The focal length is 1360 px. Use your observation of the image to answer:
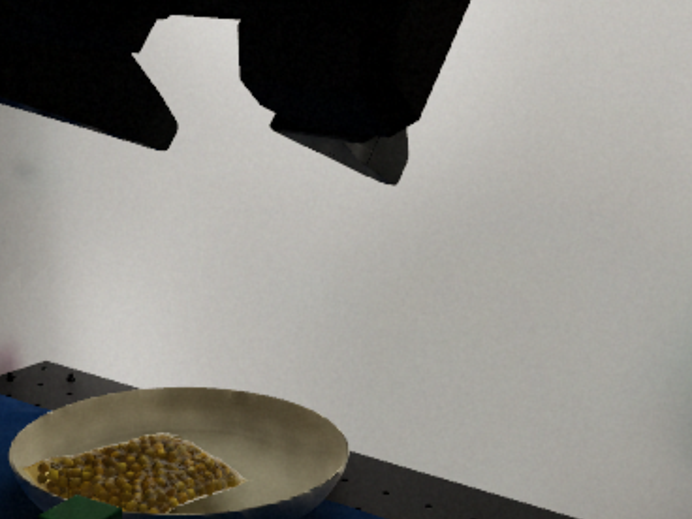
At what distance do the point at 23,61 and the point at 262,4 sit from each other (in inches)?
4.48

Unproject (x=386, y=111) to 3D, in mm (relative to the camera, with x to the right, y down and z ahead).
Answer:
(9, -33, 308)

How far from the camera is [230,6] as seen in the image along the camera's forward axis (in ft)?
1.130

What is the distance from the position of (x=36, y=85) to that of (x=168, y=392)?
1.697ft

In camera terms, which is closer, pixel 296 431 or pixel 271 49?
pixel 271 49

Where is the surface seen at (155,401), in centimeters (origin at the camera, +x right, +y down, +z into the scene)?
(-12.5, 9.3, 89.8)

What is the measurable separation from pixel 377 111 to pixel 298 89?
0.063 feet

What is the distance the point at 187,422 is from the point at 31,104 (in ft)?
1.699

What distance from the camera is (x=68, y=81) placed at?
16.25 inches

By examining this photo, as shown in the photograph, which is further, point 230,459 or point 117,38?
point 230,459

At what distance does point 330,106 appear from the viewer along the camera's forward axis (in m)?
0.312

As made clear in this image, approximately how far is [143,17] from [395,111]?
2.75 inches

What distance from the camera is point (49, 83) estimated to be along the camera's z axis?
0.407 meters

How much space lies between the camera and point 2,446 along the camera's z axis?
0.870 metres

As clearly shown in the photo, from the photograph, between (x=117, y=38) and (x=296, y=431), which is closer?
(x=117, y=38)

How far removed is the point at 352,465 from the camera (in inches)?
33.97

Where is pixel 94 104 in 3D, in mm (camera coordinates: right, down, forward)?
(-78, -48, 421)

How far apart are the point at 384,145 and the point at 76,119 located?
0.102 meters

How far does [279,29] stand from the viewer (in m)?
0.308

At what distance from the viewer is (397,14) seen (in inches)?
11.84

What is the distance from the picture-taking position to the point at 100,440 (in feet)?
2.853
